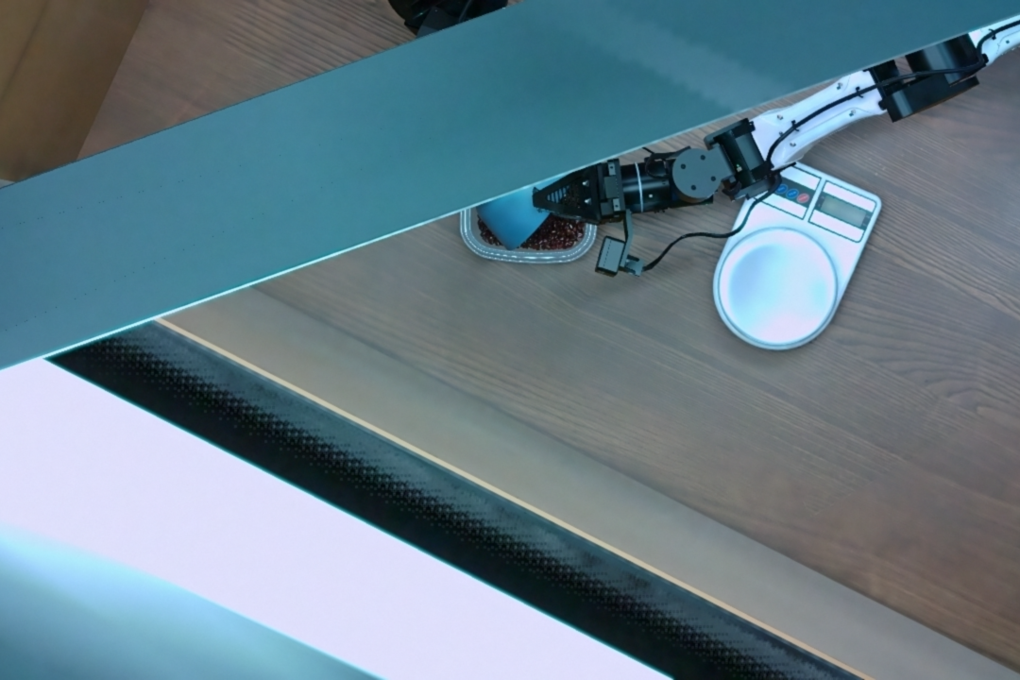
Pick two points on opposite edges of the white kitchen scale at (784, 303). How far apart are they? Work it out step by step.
Actual size ≈ 22.6 cm
Edges: (751, 344), (826, 173)
Size in pixels = sqrt((826 - 751)^2 + (344 - 173)^2) = 187 px
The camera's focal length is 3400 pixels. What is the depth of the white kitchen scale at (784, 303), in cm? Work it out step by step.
Depth = focal length * actual size / size in pixels = 3400 * 22.6 / 187 = 410.9 cm
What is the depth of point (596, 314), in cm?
413.8
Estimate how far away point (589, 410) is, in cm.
413.9
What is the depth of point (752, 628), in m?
3.721
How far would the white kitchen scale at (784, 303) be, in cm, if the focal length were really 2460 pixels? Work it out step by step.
Depth = focal length * actual size / size in pixels = 2460 * 22.6 / 187 = 297.3 cm
